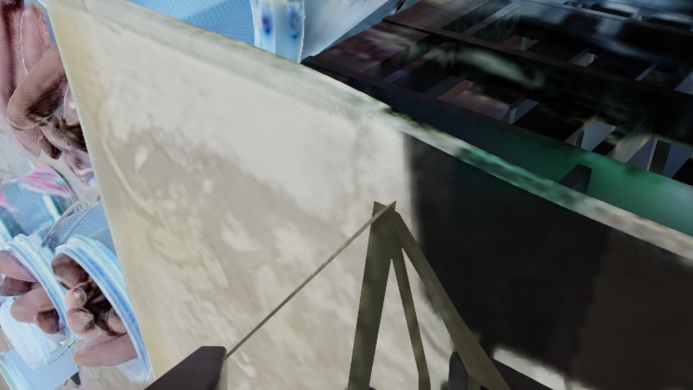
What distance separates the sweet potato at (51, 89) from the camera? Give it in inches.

The range from the camera to the sweet potato at (51, 89) is 20.8 in.

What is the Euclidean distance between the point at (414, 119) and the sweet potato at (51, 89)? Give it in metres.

The point at (414, 119) and the sweet potato at (51, 89) sit about 0.459 m from each other.

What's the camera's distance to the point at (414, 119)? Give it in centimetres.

The point at (414, 119) has a depth from the camera of 15.6 cm.

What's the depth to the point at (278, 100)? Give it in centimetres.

Along the camera's viewing axis, the point at (278, 100) is 17.6 cm out.

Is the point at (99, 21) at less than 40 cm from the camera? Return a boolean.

true

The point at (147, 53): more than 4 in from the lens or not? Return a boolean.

true

